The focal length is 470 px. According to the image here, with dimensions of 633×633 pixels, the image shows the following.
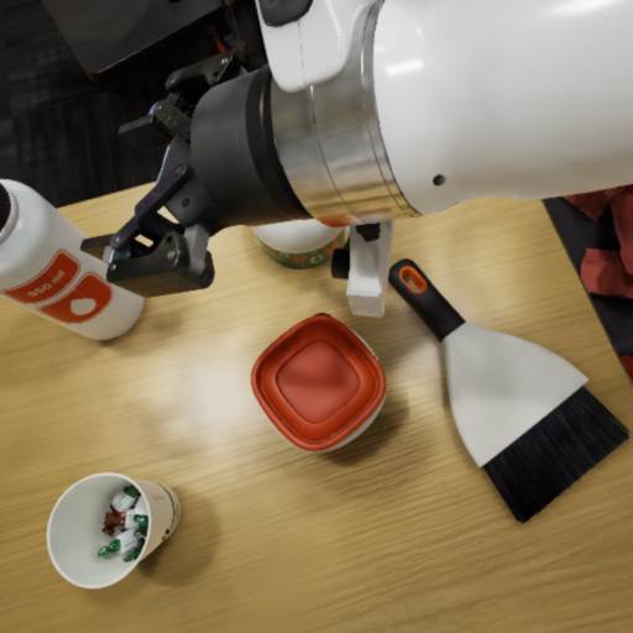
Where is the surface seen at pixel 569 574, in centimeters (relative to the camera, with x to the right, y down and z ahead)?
(24.3, 24.8, 44.8)

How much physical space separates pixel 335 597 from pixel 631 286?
674 mm

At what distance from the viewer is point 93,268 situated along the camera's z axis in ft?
1.46

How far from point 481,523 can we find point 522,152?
1.375 feet

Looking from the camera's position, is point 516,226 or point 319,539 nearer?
point 319,539

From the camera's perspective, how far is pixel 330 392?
0.44 metres

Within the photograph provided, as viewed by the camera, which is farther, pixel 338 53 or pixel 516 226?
pixel 516 226

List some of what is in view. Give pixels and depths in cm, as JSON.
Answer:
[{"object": "red lid", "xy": [315, 414], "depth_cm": 43.0}, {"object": "wrapped mint", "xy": [119, 502], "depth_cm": 45.2}, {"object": "white cup", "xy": [72, 533], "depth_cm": 41.2}]

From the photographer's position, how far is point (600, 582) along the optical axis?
1.457ft

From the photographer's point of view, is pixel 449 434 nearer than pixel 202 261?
No

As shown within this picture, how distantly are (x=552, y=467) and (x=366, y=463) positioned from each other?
0.18m

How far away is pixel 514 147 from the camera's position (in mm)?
152

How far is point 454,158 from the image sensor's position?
167 mm

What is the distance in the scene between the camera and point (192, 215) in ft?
0.80

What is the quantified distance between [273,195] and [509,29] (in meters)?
0.11

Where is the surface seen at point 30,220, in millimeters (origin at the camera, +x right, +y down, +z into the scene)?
(-224, -75, 364)

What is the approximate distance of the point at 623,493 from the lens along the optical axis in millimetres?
465

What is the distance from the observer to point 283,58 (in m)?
0.18
